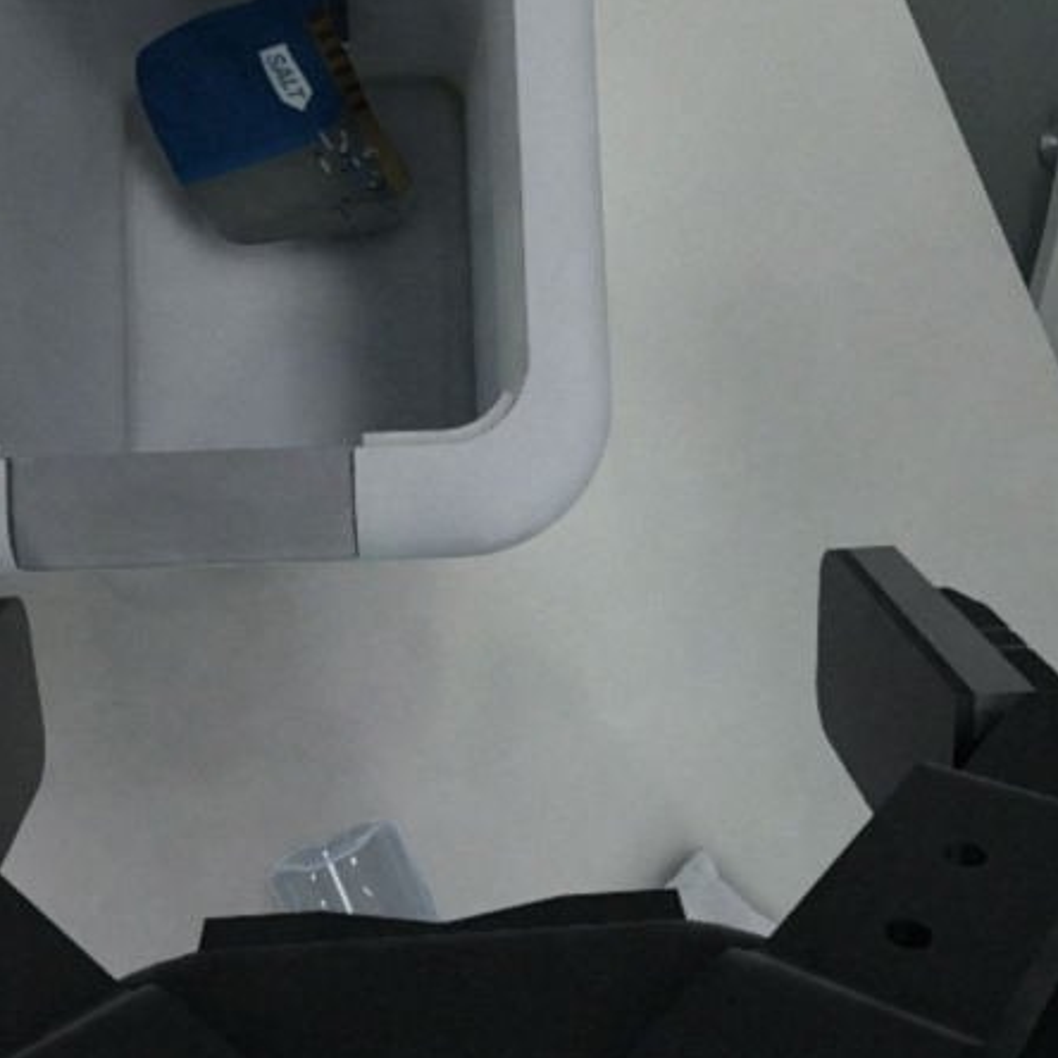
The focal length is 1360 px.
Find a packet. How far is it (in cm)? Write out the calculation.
Pixel: (268, 60)
Edge pixels: (161, 147), (361, 86)
Apparent span = √((361 - 161)² + (147 - 86)²) = 209 px
True span ≈ 8.7 cm
Distance from the camera = focal length · true span / apparent span = 1360 · 8.7 / 209 = 56.6 cm
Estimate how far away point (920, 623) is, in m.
0.125
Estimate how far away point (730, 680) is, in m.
0.627
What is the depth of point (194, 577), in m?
0.625
